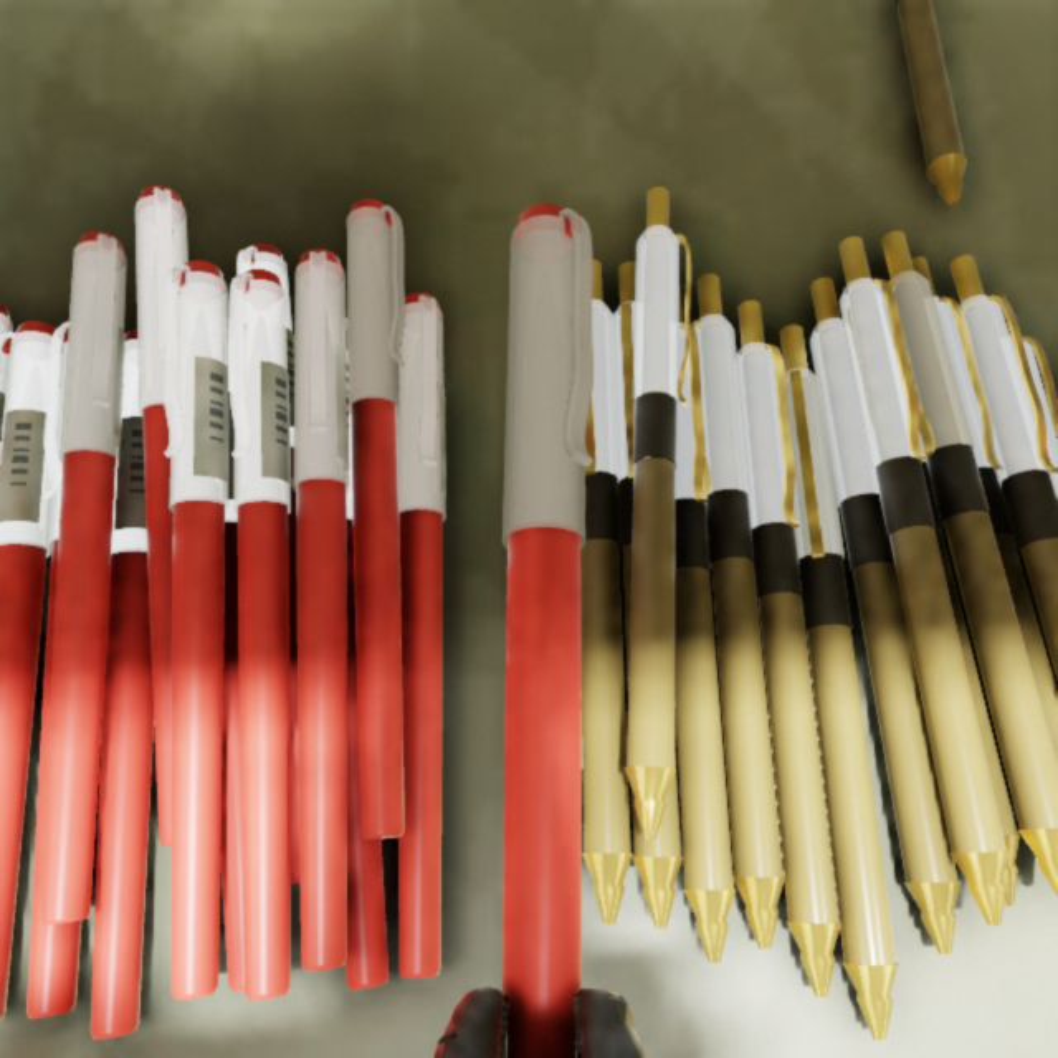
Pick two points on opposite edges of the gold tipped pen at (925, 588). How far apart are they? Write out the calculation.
True size ≈ 14.4 cm
Endpoints: (855, 236), (992, 925)
Size in pixels = √((992 - 855)² + (925 - 236)²) = 702 px
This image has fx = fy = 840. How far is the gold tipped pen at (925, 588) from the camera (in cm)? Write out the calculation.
Distance = focal length · true size / size in pixels = 840 · 14.4 / 702 = 17.2 cm
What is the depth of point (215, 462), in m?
0.17
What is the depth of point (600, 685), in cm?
16.3
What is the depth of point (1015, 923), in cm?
15.7
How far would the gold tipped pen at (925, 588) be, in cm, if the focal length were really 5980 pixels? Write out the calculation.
Distance = focal length · true size / size in pixels = 5980 · 14.4 / 702 = 122.7 cm
